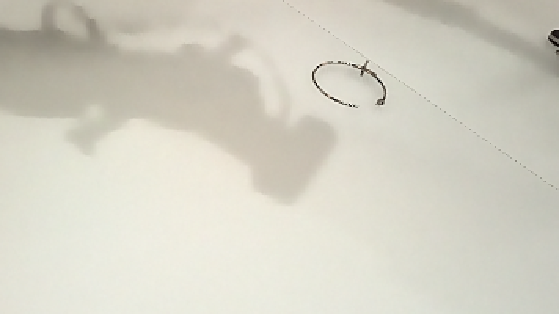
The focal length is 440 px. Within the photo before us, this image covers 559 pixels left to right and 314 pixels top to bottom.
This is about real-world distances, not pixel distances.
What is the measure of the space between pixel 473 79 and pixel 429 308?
0.266 meters

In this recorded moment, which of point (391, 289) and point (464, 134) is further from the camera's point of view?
point (464, 134)

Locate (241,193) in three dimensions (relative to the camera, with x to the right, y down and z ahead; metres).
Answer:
(-0.020, 0.018, 0.210)

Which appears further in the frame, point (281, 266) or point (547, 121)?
point (547, 121)

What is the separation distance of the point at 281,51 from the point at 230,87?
0.261ft

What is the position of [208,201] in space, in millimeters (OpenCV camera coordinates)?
(-34, 21, 199)

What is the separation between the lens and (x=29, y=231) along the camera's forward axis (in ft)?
0.515

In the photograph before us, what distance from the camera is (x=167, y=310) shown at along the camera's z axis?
0.505ft

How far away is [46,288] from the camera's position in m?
0.144

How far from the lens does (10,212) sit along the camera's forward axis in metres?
0.160

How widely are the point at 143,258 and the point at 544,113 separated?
1.154 ft

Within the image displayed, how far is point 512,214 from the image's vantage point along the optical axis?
0.267 meters

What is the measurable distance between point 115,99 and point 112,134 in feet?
0.101

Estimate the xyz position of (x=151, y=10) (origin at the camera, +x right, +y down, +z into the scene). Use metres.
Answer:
(-0.102, -0.116, 0.331)

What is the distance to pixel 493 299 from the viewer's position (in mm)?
212

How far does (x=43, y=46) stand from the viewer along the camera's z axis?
251 mm

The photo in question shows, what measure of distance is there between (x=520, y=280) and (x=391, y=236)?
0.062 m

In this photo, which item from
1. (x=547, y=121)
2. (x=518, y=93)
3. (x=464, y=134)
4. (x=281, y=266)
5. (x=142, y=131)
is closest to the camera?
(x=281, y=266)

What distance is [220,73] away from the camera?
289mm

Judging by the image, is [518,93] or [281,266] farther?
[518,93]

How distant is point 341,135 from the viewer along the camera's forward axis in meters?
0.275

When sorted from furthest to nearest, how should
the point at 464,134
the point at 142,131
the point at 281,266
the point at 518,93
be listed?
the point at 518,93, the point at 464,134, the point at 142,131, the point at 281,266

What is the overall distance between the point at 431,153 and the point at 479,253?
0.251 ft
